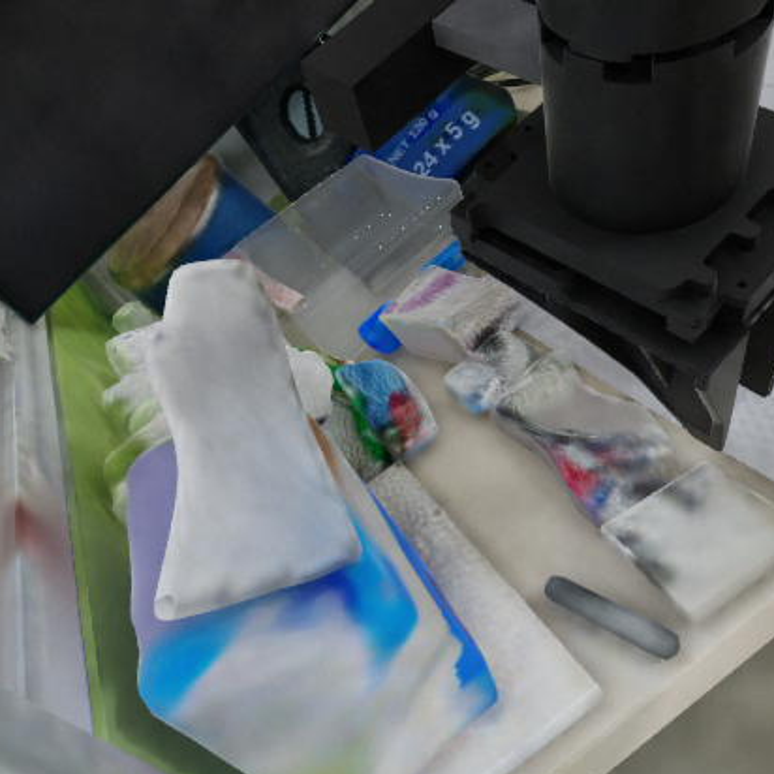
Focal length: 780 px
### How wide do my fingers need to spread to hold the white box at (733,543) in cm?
5.7 cm

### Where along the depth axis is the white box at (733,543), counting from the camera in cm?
30.9 cm

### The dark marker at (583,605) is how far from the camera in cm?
32.5 cm

